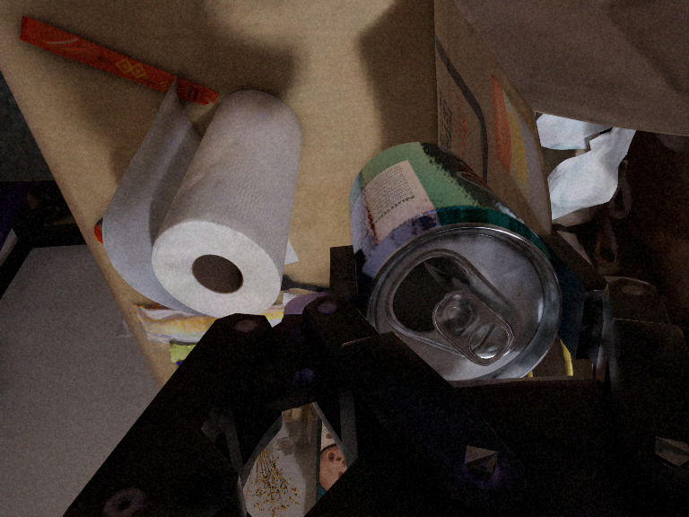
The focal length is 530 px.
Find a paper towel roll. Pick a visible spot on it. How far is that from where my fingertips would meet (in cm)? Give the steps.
Where the fingertips would meet: pixel (440, 264), depth ≈ 16.9 cm
Paper towel roll: pixel (186, 232), depth ≈ 42.5 cm
Ahead = object depth - fingertip depth = 42.5 - 16.9 = 25.6 cm
Right of the fingertips ≈ -15.9 cm
Down from the fingertips ≈ -2.3 cm
Straight-line distance = √(ahead² + right² + down²) = √(25.6² + (-15.9)² + (-2.3)²) = 30.2 cm
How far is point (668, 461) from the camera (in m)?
0.068
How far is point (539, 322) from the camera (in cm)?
14.5
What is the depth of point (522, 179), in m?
0.325
